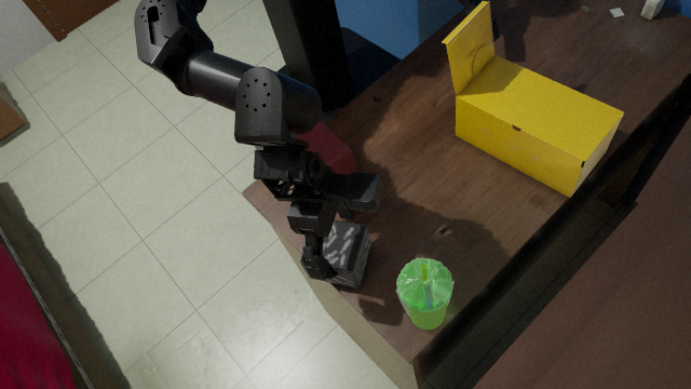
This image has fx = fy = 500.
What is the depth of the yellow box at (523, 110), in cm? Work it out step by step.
True span ≈ 35.9 cm
Endpoints: (441, 42), (593, 168)
Span in the image = √((593 - 441)² + (168 - 42)²) = 197 px
Distance from the camera = focal length × true span / span in the image = 500 × 35.9 / 197 = 91.1 cm
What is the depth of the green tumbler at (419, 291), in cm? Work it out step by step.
True span ≈ 8.2 cm
Endpoints: (396, 284), (448, 300)
Span in the image = √((448 - 396)² + (300 - 284)²) = 54 px
Distance from the camera = focal length × true span / span in the image = 500 × 8.2 / 54 = 75.9 cm
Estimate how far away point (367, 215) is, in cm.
101.0
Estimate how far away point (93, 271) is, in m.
1.970
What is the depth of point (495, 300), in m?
1.233
